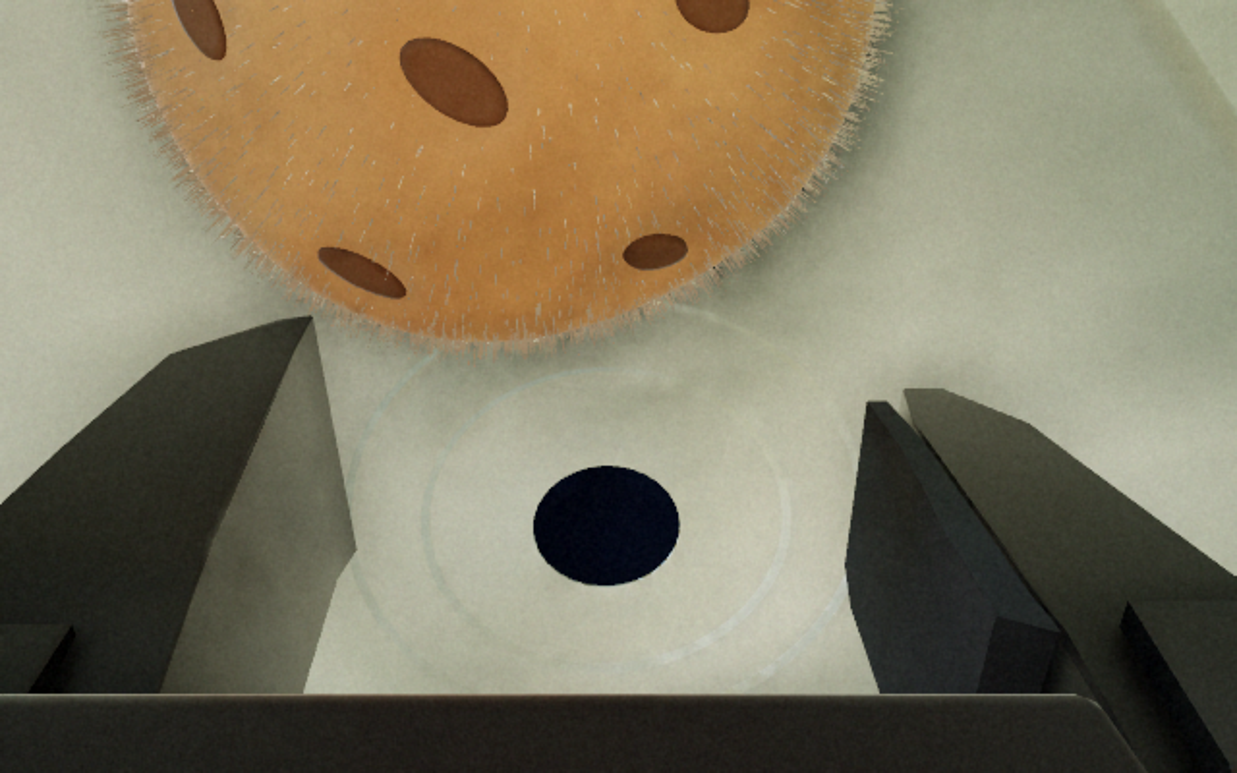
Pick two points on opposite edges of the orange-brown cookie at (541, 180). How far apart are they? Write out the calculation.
True size: about 4.9 cm
Opposite edges: (181, 180), (815, 180)
Apparent size = 815 - 181 = 634 px
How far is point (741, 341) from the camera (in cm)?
11.4
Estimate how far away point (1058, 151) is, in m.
0.103
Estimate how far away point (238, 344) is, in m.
0.091
